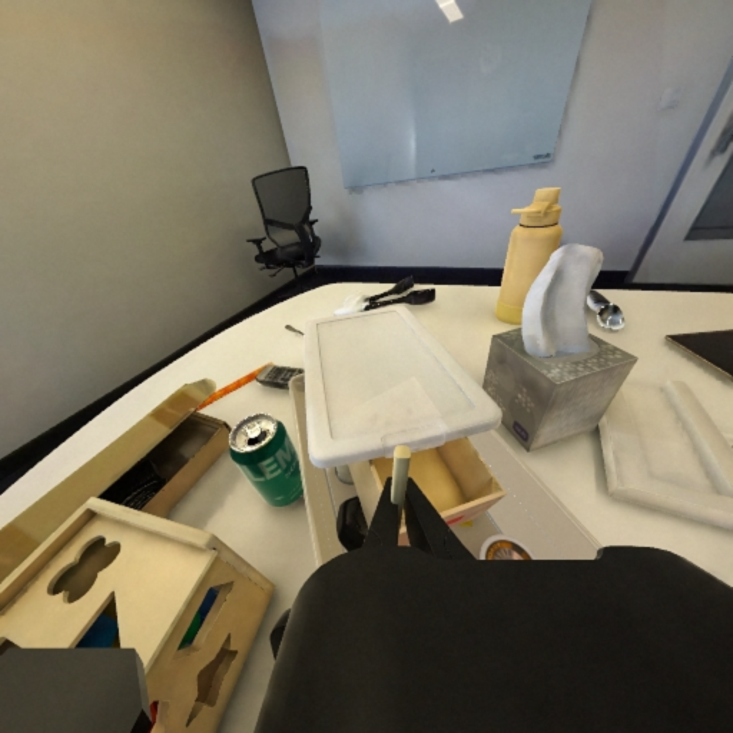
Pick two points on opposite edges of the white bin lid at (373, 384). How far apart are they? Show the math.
Real size ≈ 20.3 cm
Endpoints: (305, 396), (465, 369)
Size in the image = √((465 − 305)² + (396 − 369)²) = 162 px
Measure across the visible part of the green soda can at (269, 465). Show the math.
Real size ≈ 12.4 cm
Endpoints: (246, 418), (289, 503)
Size in the image = √((289 − 246)² + (503 − 418)²) = 95 px
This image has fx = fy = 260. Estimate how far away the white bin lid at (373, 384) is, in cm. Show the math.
Distance from the camera = focal length × real size / size in the image = 260 × 20.3 / 162 = 32.6 cm
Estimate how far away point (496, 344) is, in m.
0.369
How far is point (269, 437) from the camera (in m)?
0.287
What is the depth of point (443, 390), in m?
0.310
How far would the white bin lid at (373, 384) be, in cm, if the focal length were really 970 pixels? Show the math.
Distance from the camera = focal length × real size / size in the image = 970 × 20.3 / 162 = 121.5 cm
